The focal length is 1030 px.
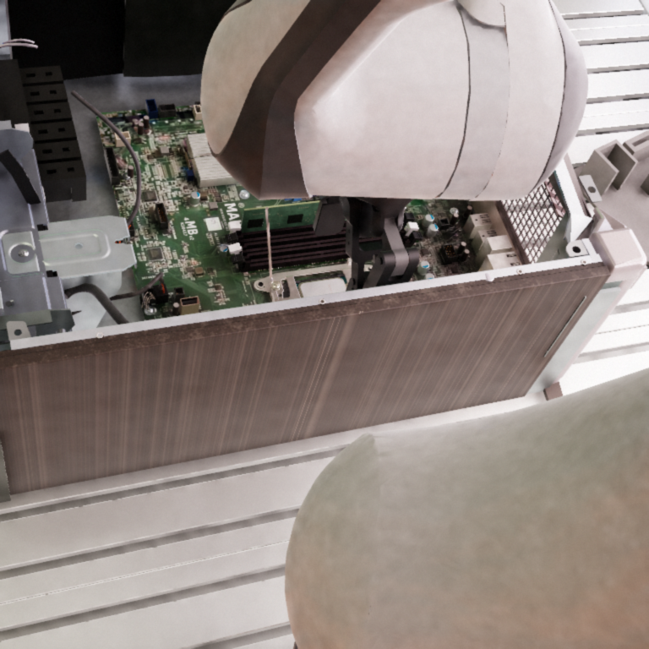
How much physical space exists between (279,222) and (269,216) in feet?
0.042

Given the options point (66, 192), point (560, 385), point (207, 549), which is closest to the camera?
point (207, 549)

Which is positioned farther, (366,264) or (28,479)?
(366,264)

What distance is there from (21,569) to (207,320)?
9.08 inches

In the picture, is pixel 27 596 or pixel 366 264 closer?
pixel 27 596

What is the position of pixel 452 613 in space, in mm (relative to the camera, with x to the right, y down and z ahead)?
(38, 85, 304)

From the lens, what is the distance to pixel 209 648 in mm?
694

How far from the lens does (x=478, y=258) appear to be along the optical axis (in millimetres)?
869

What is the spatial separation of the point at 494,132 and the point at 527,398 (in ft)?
1.323

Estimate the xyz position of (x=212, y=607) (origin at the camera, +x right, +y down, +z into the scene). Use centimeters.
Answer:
(-7.5, 19.1, 69.7)

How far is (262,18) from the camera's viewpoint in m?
0.424

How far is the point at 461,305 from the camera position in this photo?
0.668 metres

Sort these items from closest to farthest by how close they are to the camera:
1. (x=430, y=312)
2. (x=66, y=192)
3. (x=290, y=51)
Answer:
(x=290, y=51)
(x=430, y=312)
(x=66, y=192)

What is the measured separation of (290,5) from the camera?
1.293ft

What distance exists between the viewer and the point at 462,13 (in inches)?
18.69

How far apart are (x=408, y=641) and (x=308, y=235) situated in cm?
56.8

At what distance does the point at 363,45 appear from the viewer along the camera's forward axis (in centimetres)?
38.2

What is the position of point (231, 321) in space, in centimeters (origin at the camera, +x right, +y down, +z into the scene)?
(-5.5, -0.2, 61.9)

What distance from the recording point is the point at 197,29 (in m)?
0.867

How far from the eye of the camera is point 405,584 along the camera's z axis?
0.312m

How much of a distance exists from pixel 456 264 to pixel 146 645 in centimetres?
39.8

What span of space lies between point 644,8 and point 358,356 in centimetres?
67.7

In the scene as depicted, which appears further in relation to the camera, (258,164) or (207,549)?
(207,549)
